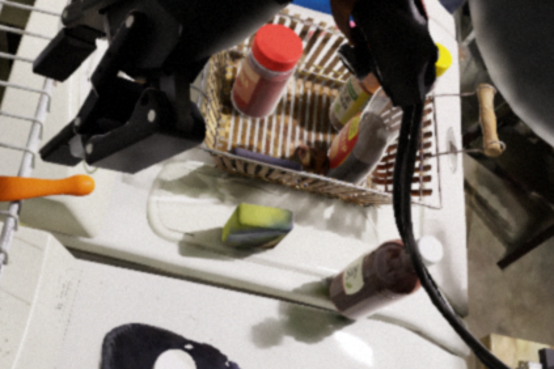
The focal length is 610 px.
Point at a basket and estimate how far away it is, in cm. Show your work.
Pixel: (218, 72)
Edge pixels: (281, 184), (323, 21)
Size in the image = √((323 - 281)² + (184 - 21)²) = 168 px
Actual size ≈ 24.2 cm
Distance from the camera = focal length · actual size / size in the image = 610 · 24.2 / 168 = 87.9 cm
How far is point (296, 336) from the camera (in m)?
0.742
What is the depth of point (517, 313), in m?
1.950
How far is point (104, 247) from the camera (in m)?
0.734
